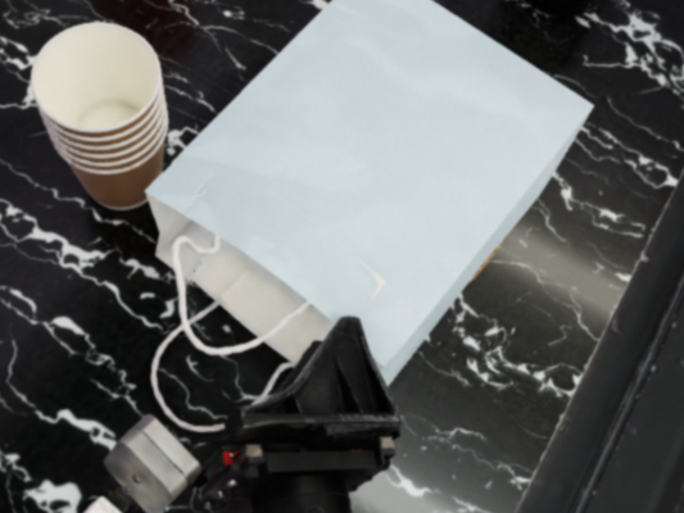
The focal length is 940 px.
**Question:** What's the depth to the light blue paper bag at pixel (386, 86)?
**Answer:** About 685 mm.

**Question:** Given 600 mm, is the point at (593, 136) nearer the camera than that?
**Answer:** No.

**Question:** I'm wondering how far the light blue paper bag at pixel (386, 86) is from the paper cup at pixel (103, 73).
**Answer:** About 212 mm.

